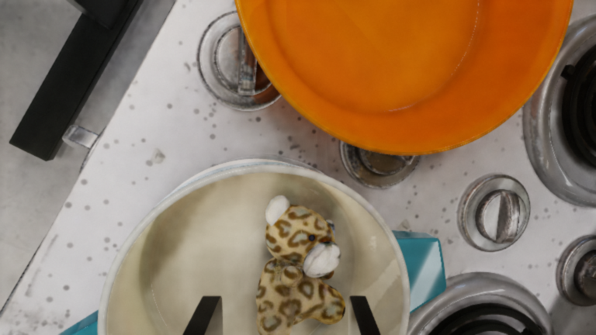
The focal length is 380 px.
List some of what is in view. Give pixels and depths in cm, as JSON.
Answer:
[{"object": "beige spotted toy", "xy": [306, 247], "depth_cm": 17.7}, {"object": "hob knob", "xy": [503, 208], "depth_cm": 24.1}]

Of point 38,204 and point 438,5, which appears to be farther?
point 38,204

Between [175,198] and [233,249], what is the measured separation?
0.240 ft

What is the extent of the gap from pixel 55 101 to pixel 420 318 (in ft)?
2.189

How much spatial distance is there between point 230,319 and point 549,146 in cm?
22.6

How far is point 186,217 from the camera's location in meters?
0.194

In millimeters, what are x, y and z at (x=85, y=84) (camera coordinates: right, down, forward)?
(-365, -142, 648)

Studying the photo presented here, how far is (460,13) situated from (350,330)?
0.180 metres

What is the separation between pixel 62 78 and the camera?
640 mm

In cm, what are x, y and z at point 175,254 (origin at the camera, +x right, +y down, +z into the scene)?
(-6.3, 4.5, 19.5)

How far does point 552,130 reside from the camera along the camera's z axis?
25.1 cm

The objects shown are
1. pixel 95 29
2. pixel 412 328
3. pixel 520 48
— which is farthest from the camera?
pixel 95 29

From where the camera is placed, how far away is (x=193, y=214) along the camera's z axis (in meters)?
0.194

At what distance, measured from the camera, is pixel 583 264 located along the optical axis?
265 millimetres

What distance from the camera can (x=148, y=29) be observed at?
716 mm

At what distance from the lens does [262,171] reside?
142 millimetres

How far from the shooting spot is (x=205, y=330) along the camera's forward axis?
0.394 ft

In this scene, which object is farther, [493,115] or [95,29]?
[95,29]
